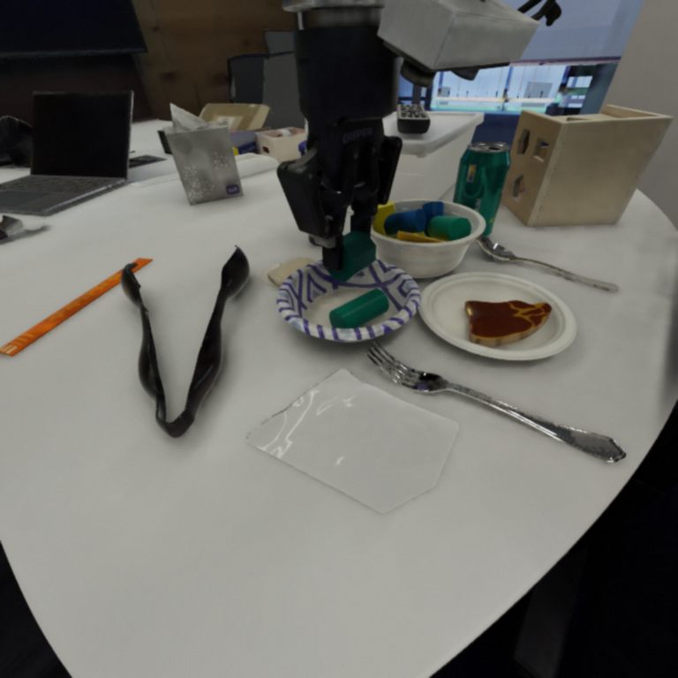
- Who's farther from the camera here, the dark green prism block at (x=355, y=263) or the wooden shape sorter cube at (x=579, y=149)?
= wooden shape sorter cube
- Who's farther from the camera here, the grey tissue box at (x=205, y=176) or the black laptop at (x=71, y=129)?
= black laptop
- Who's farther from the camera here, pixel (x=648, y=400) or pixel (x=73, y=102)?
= pixel (x=73, y=102)
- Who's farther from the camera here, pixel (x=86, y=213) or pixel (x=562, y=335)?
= pixel (x=86, y=213)
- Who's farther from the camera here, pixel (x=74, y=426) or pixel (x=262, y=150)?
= pixel (x=262, y=150)
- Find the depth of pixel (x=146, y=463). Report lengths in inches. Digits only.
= 9.4
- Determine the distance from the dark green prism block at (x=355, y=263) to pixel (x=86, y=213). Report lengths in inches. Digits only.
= 27.4
